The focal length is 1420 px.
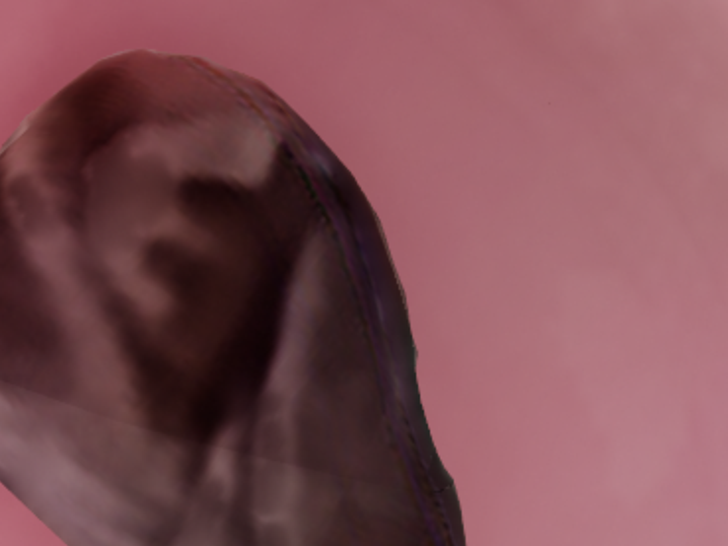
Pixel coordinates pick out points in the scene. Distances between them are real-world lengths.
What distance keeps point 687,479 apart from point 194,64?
91mm

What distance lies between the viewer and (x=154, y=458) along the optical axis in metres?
0.16

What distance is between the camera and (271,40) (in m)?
0.19

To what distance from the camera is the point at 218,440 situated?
0.532 ft

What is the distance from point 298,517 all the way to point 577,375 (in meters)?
0.06

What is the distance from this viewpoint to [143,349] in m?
0.17

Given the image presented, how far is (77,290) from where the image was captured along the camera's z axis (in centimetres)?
17.0

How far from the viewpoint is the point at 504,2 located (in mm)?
187

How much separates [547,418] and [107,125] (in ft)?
0.24

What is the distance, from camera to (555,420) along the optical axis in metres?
0.20

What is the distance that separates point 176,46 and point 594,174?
0.06 m

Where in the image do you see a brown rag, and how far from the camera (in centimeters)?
(158,428), 16.3 centimeters

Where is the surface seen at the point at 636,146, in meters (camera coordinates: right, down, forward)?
(0.037, -0.017, 0.190)

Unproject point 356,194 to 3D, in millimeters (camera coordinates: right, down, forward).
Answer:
(-1, -9, 167)

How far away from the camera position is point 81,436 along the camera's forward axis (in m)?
0.17
